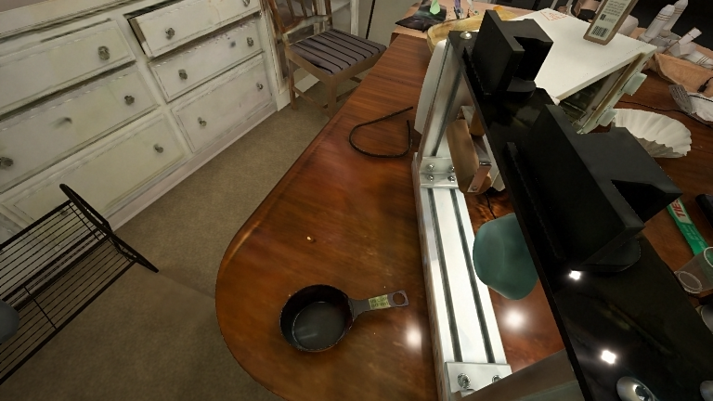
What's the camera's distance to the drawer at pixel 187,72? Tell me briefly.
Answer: I'd say 4.6 feet.
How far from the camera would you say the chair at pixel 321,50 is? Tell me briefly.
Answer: The chair at pixel 321,50 sits about 5.5 feet away.
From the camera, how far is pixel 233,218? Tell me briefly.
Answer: Roughly 4.8 feet from the viewpoint.
